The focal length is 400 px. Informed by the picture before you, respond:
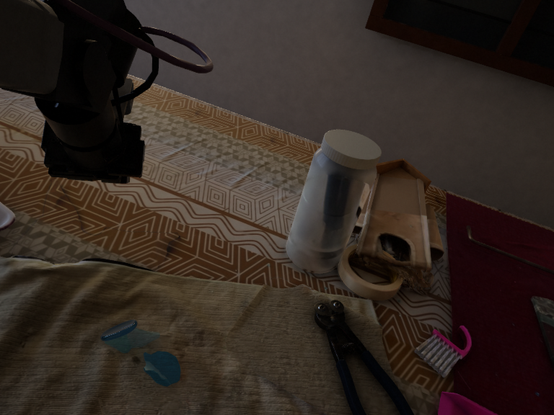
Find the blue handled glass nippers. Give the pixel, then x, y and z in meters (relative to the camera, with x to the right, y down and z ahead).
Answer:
[329, 322], at (0.070, 0.153, 0.532)

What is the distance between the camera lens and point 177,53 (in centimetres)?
227.6

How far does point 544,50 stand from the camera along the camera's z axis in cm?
168.6

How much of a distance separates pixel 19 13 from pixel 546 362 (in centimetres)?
72.4

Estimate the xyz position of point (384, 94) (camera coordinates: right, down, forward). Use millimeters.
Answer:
(540, -569, 2010)

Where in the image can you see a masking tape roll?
(356, 284)

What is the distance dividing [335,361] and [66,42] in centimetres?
43.7

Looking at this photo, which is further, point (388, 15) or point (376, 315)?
point (388, 15)

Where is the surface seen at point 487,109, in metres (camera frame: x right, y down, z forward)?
(0.997, -0.465, 1.885)

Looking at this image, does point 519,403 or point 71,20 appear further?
point 519,403

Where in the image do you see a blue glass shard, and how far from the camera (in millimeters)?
(159,362), 448 millimeters

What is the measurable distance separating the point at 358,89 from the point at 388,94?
0.15 metres

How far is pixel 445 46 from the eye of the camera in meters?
1.76

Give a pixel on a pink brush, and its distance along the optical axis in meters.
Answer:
[443, 349], 0.547 meters

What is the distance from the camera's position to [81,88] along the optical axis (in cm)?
28.8

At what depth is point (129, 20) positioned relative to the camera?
36.9cm

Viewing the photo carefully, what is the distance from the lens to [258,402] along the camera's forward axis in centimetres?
44.1

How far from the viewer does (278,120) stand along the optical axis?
2.28m

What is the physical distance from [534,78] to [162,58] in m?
1.90

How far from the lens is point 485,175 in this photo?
204.6cm

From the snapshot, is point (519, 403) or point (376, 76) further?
point (376, 76)
